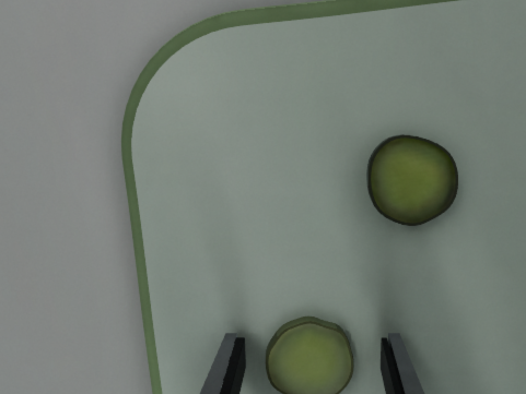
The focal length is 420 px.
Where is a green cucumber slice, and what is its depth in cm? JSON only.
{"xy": [326, 359], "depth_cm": 15.2}
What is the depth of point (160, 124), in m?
0.154
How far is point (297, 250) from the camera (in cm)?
15.6
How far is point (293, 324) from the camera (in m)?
0.153
